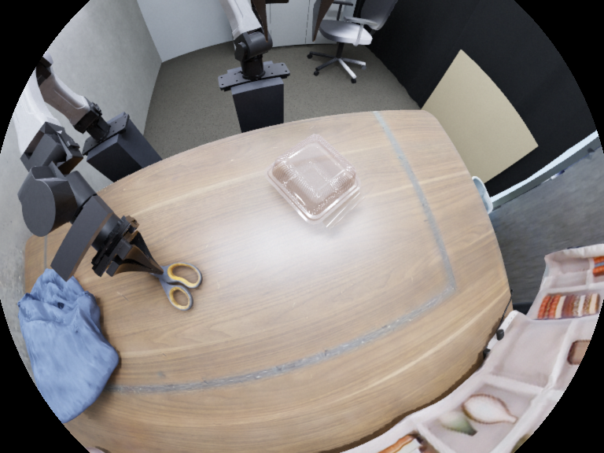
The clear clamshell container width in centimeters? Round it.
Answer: 14 centimetres.
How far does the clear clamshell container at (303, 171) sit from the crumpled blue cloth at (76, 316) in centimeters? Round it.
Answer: 50 centimetres.
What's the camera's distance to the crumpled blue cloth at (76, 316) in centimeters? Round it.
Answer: 21 centimetres.
